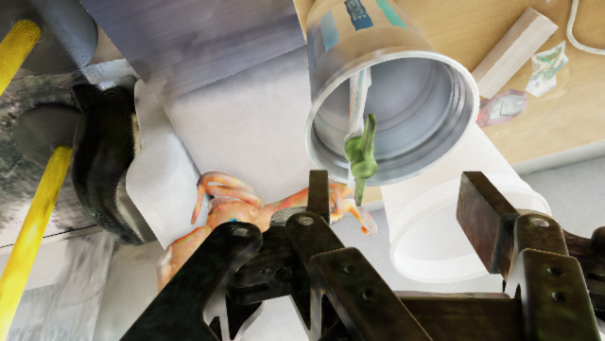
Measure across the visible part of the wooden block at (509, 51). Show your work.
Actual size ≈ 2.8 cm
Opposite edges: (499, 41), (522, 64)
Size in pixels = √((522 - 499)² + (64 - 41)²) = 33 px
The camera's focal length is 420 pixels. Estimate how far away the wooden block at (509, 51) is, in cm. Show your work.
Depth = focal length × actual size / size in pixels = 420 × 2.8 / 33 = 35.6 cm
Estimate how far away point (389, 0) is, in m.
0.28
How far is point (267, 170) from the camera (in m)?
1.18
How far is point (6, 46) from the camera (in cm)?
106.5
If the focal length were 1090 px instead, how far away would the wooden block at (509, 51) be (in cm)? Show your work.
Depth = focal length × actual size / size in pixels = 1090 × 2.8 / 33 = 92.5 cm
